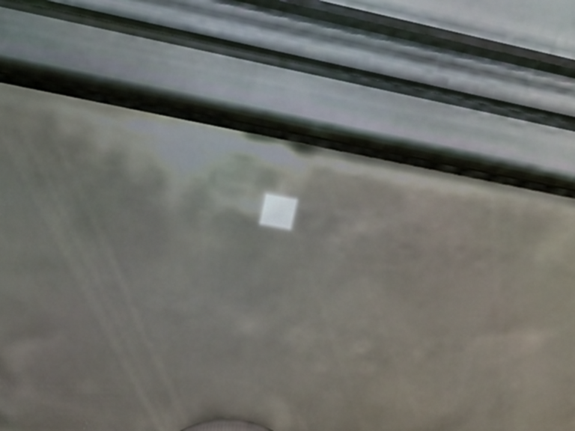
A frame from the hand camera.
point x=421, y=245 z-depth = 9.6 cm
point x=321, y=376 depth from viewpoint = 10.3 cm
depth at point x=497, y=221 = 9.6 cm
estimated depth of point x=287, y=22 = 9.4 cm
